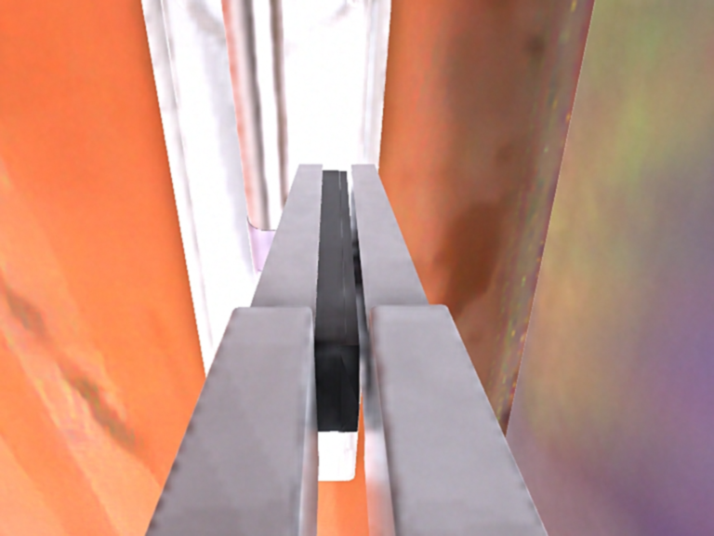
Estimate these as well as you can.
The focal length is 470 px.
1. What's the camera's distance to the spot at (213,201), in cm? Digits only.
26.0
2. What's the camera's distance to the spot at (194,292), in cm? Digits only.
29.9
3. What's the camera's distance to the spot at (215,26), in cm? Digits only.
21.6
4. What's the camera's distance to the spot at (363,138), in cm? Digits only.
24.9
